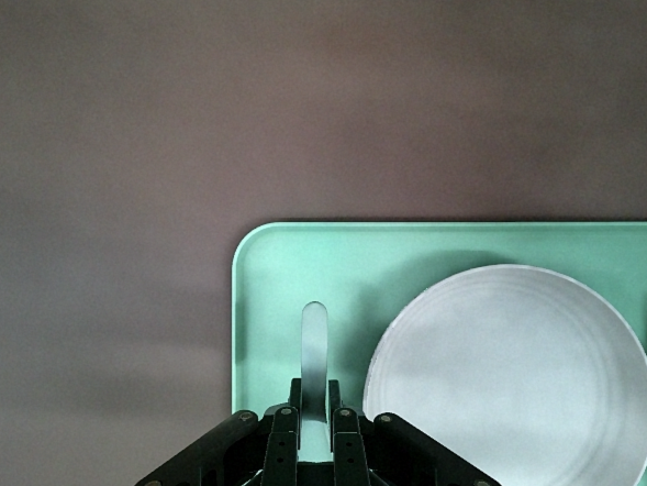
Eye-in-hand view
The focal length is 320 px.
Input: Can you tell how far the surface at (140, 224) is from the camera?
A. 51.7 cm B. 24.6 cm
Output: B
Input: Estimate, in the real 3D scene, the distance from the surface at (56, 61) to the surface at (500, 432).
A. 11.6 cm B. 22.7 cm C. 87.2 cm D. 44.4 cm
Output: D
Input: Does the surface at (500, 432) lie beyond 50 cm of the camera?
A. No B. Yes
Output: A
